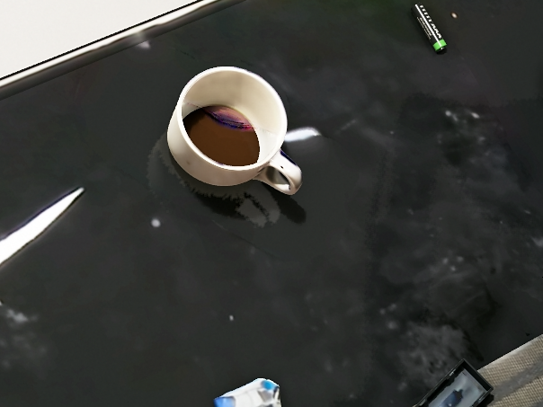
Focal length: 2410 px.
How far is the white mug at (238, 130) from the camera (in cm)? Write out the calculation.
Physical span ≈ 9.3 cm
Edge pixels: (231, 185), (246, 69)
Apparent span = sqrt((246 - 231)^2 + (185 - 69)^2) = 117 px
Distance from the camera = focal length * physical span / apparent span = 2410 * 9.3 / 117 = 191.6 cm
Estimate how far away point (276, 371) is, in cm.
188.9
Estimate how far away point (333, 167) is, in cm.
196.3
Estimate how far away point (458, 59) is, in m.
2.023
